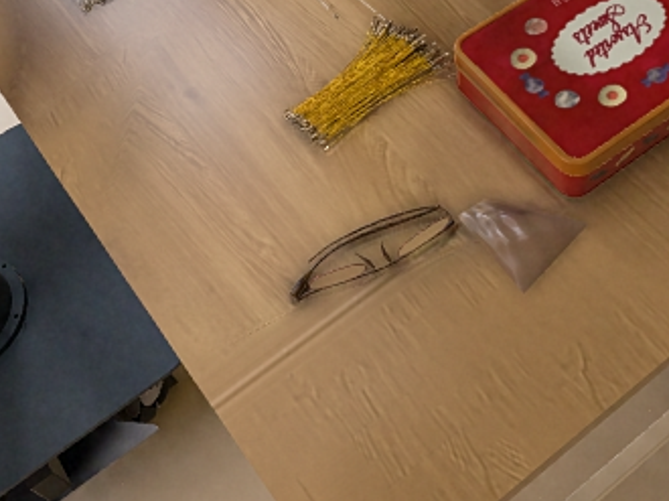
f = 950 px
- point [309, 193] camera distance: 78.8 centimeters
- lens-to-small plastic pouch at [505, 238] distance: 72.8 centimeters
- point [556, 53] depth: 75.1 centimeters
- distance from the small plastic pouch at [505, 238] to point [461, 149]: 9.7 centimeters
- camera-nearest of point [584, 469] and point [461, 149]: point [461, 149]
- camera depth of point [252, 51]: 87.3 centimeters
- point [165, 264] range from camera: 78.0 centimeters
